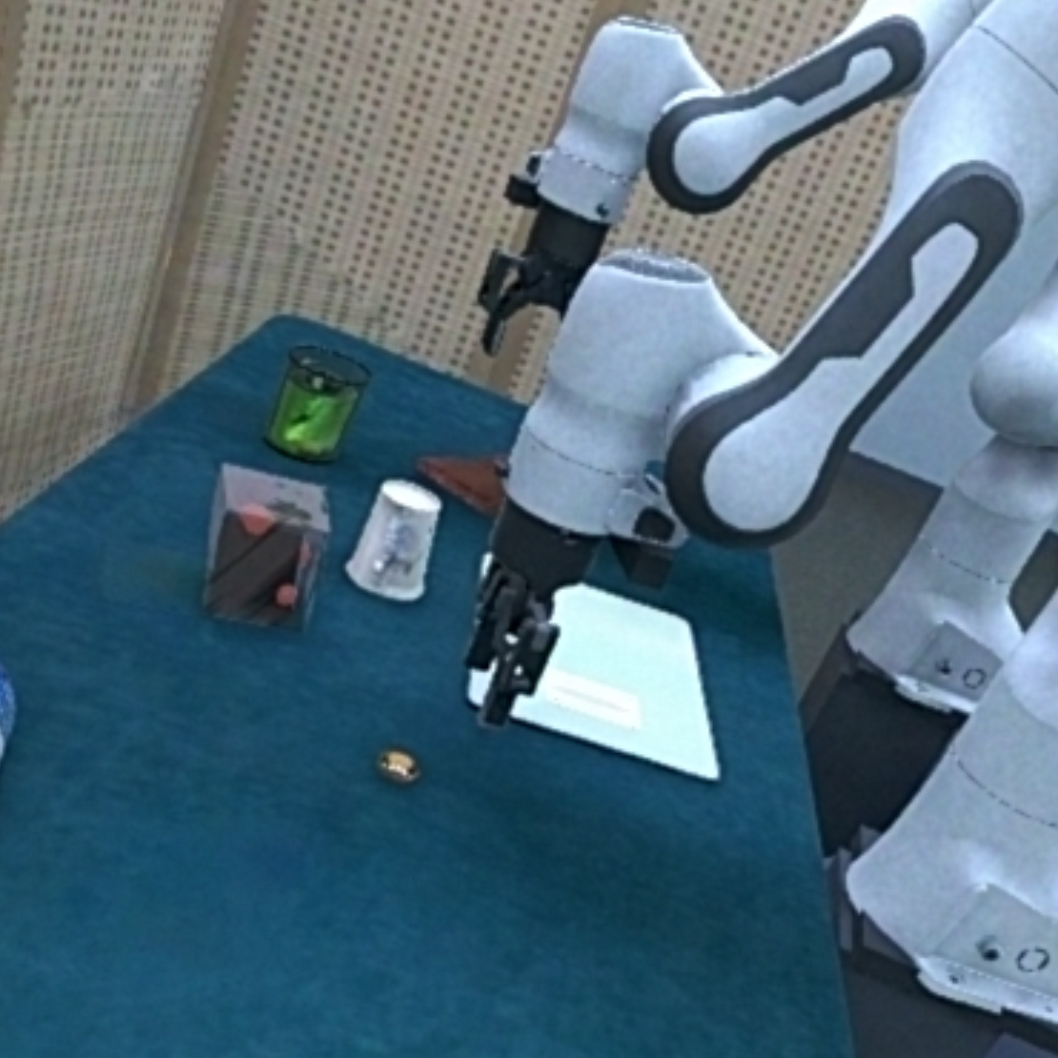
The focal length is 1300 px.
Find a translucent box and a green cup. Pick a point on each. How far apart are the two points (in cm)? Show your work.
Translucent box: at (247, 584), depth ≈ 102.7 cm
Green cup: at (310, 424), depth ≈ 132.9 cm
Gap across the image ≈ 19.1 cm
Depth gap = 132.9 − 102.7 = 30.2 cm
Straight-line distance = √(gap across the image² + depth gap²) = √(19.1² + 30.2²) = 35.7 cm
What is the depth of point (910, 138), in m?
0.755
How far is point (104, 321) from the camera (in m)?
1.833
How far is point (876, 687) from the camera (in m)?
1.396
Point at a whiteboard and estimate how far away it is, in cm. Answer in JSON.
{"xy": [641, 656], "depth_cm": 124.8}
